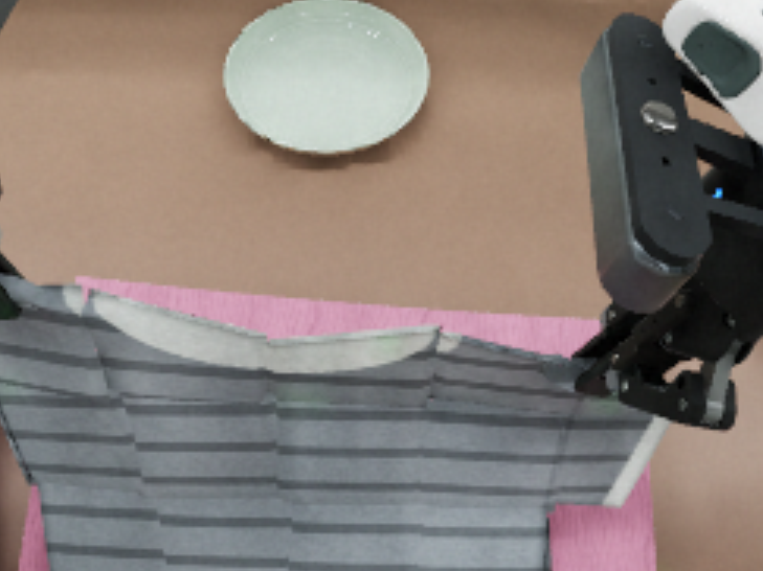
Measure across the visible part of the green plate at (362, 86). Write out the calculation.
True size ≈ 20.1 cm
Edges: (222, 75), (427, 75)
Apparent size = 427 - 222 = 205 px
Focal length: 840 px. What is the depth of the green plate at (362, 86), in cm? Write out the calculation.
Distance = focal length × true size / apparent size = 840 × 20.1 / 205 = 82.4 cm
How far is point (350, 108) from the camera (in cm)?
79.6
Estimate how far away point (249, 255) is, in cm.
69.8
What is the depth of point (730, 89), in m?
0.294
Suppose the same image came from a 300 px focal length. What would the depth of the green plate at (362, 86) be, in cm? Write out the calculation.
Distance = focal length × true size / apparent size = 300 × 20.1 / 205 = 29.4 cm
